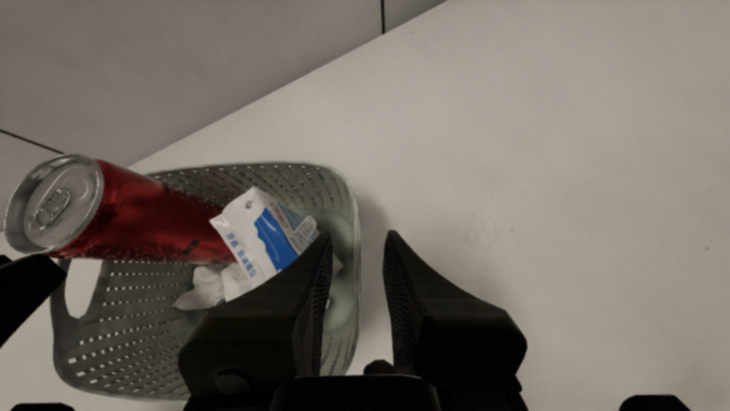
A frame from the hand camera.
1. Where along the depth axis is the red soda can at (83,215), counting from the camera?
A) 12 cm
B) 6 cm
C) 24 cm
A)
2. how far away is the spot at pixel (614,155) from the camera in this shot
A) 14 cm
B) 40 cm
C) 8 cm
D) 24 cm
D)
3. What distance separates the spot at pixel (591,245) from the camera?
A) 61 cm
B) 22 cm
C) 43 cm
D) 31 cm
B)
